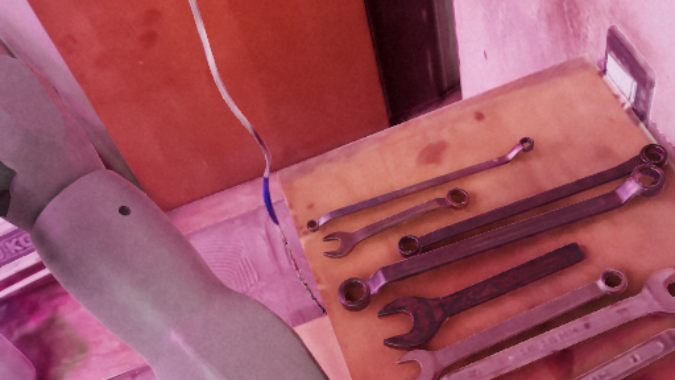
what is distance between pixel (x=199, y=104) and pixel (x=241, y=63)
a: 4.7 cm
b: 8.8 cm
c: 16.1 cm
c
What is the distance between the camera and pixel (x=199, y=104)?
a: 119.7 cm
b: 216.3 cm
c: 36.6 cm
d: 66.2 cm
b
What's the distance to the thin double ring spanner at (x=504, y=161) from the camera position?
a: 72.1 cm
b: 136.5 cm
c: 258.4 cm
a
